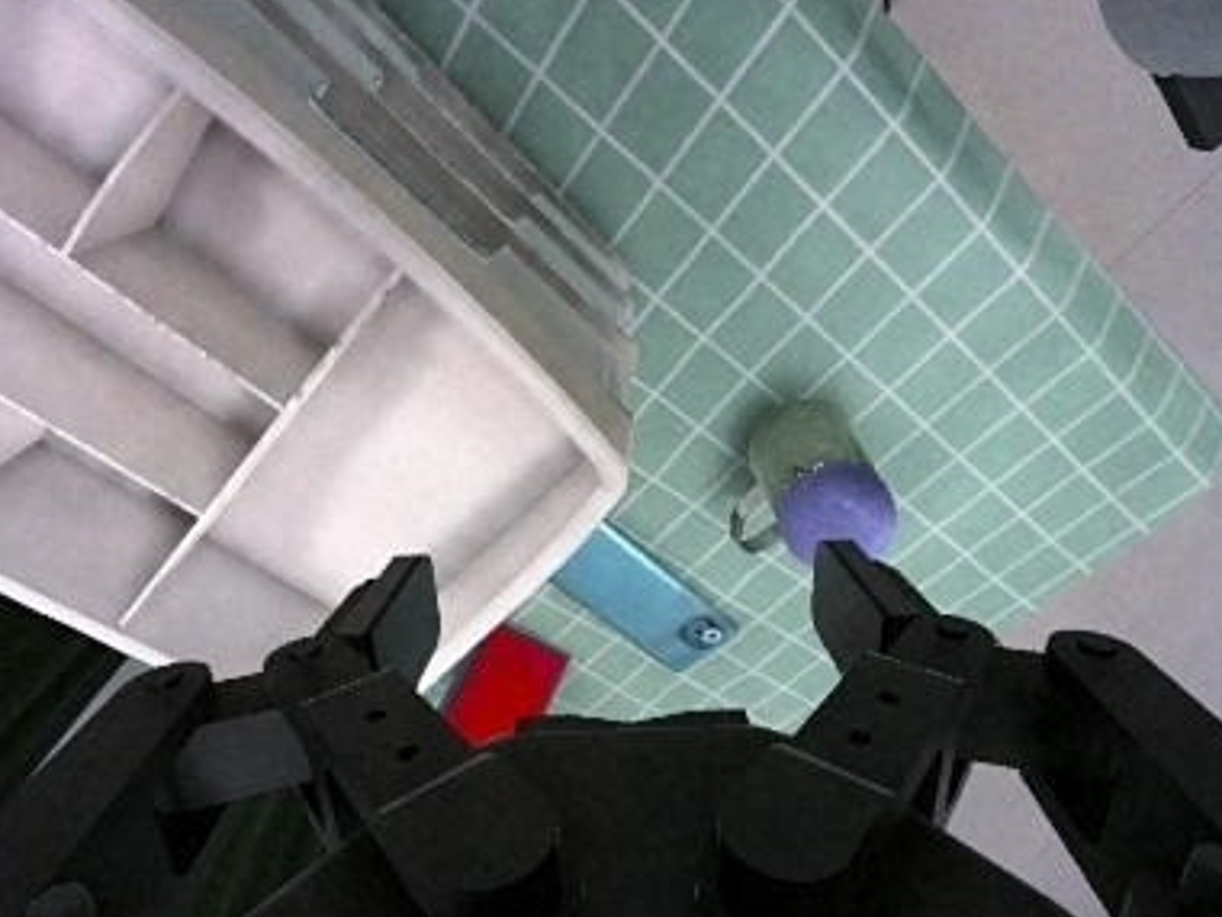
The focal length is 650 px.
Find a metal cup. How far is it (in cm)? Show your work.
Pixel: (811, 423)
Endpoints: (740, 499), (852, 423)
Apparent size = sqrt((852 - 740)^2 + (499 - 423)^2) = 135 px
True size: about 8.6 cm
Distance from the camera = focal length * true size / apparent size = 650 * 8.6 / 135 = 41.4 cm
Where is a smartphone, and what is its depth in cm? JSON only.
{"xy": [680, 622], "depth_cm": 52.6}
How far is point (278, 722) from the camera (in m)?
0.098
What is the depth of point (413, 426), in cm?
22.4
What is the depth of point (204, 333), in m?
0.175
